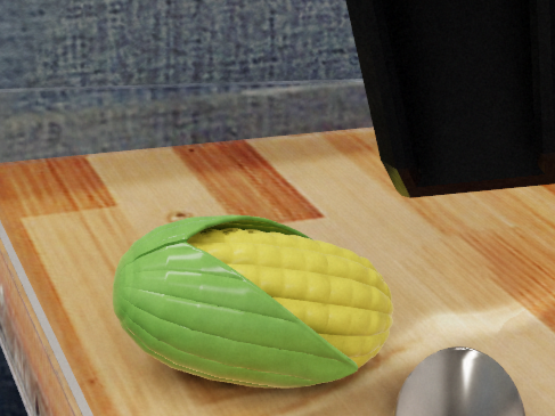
Input: Taking depth into account, what's the distance between the spot at pixel (543, 117) and the spot at pixel (385, 153), in millimeters?
Output: about 22 millimetres
Input: Depth-wise, the spot at pixel (385, 153) or the spot at pixel (288, 128): which comes first?
Output: the spot at pixel (385, 153)
Input: What's the distance to the spot at pixel (119, 2) from the camera position, in millimeters?
Output: about 347 millimetres
Input: Where along the depth axis is the spot at pixel (543, 117), counting from the camera, in millimeters?
Output: about 123 millimetres
Input: Answer this for the image: the spot at pixel (133, 291) closer to the camera than the spot at pixel (468, 206)? True or false?
Output: true
